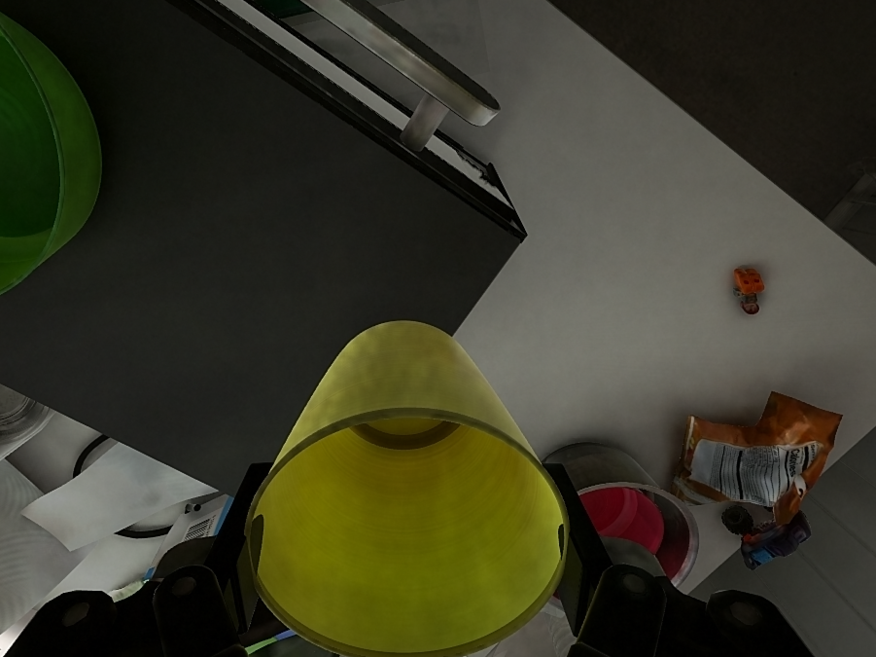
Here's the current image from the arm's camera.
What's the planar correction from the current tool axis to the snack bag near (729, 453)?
right: 11.9 in, down: 7.2 in
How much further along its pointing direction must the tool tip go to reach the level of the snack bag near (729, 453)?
10.4 in
